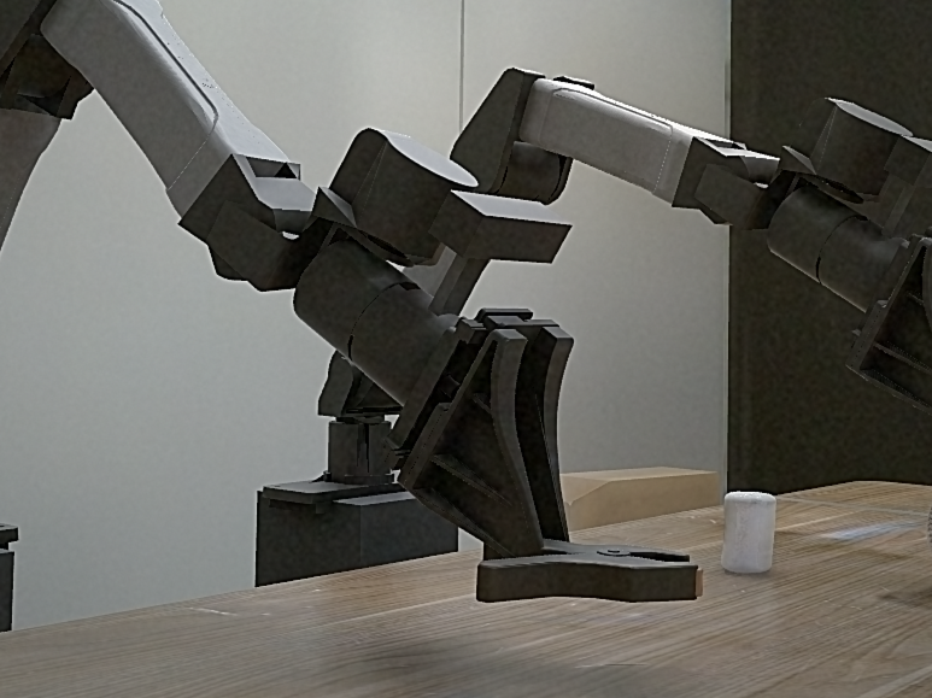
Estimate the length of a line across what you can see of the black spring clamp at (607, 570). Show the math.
Actual span ~ 11.3 cm
Edges: (477, 570), (704, 570)
Span in pixels = 704 - 477 = 227 px
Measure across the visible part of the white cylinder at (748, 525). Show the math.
Actual span ~ 5.5 cm
Edges: (746, 573), (750, 491)
Span in pixels = sqrt((750 - 746)**2 + (573 - 491)**2) = 82 px
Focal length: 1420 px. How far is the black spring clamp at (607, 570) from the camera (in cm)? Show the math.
Distance from the camera = focal length * actual span / span in pixels = 1420 * 11.3 / 227 = 70.7 cm
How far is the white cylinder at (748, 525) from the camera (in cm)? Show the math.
Distance from the camera = focal length * actual span / span in pixels = 1420 * 5.5 / 82 = 95.2 cm
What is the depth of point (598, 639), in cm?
76.5
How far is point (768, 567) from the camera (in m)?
0.97
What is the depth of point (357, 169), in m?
0.79
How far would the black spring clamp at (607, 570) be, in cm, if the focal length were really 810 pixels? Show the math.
Distance from the camera = focal length * actual span / span in pixels = 810 * 11.3 / 227 = 40.3 cm
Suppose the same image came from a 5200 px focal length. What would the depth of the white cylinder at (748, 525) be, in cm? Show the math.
Distance from the camera = focal length * actual span / span in pixels = 5200 * 5.5 / 82 = 348.8 cm
